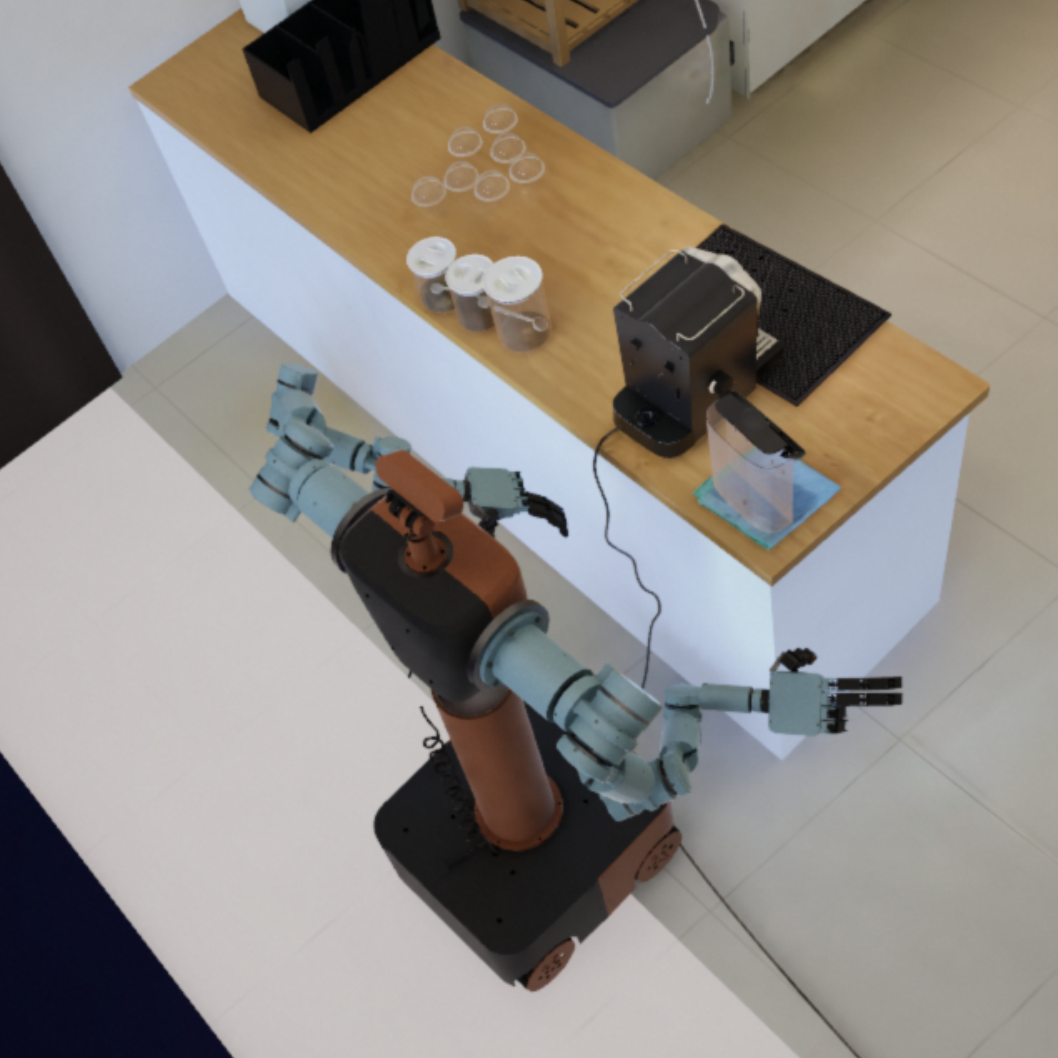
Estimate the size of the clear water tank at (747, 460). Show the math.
Physical span ~ 21.2 cm
Edges: (706, 424), (792, 500)
Span in pixels = sqrt((792 - 706)**2 + (500 - 424)**2) = 115 px
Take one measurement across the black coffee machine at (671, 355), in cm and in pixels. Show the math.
Physical span ~ 38.1 cm
Edges: (613, 409), (754, 280)
Span in pixels = sqrt((754 - 613)**2 + (409 - 280)**2) = 191 px
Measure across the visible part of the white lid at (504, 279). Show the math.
Physical span ~ 12.0 cm
Edges: (483, 279), (541, 279)
Span in pixels = 541 - 483 = 58 px
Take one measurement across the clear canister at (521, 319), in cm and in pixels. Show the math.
Physical span ~ 11.3 cm
Edges: (494, 325), (547, 314)
Span in pixels = sqrt((547 - 494)**2 + (325 - 314)**2) = 54 px
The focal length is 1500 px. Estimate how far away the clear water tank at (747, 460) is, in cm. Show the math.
Depth = focal length * physical span / span in pixels = 1500 * 21.2 / 115 = 276.5 cm
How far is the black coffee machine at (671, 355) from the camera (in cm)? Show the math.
Depth = focal length * physical span / span in pixels = 1500 * 38.1 / 191 = 299.2 cm
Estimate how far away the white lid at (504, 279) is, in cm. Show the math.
Depth = focal length * physical span / span in pixels = 1500 * 12.0 / 58 = 310.3 cm
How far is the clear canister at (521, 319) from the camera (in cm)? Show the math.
Depth = focal length * physical span / span in pixels = 1500 * 11.3 / 54 = 313.9 cm
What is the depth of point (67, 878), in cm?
367.5
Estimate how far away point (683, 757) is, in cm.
257.2
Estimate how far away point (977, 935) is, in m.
3.168
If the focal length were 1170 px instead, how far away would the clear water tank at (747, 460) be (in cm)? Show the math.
Depth = focal length * physical span / span in pixels = 1170 * 21.2 / 115 = 215.7 cm
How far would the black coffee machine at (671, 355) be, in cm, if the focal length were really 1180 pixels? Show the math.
Depth = focal length * physical span / span in pixels = 1180 * 38.1 / 191 = 235.4 cm
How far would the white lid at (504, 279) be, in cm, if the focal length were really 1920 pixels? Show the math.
Depth = focal length * physical span / span in pixels = 1920 * 12.0 / 58 = 397.2 cm
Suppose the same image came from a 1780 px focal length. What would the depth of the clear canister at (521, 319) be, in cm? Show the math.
Depth = focal length * physical span / span in pixels = 1780 * 11.3 / 54 = 372.5 cm
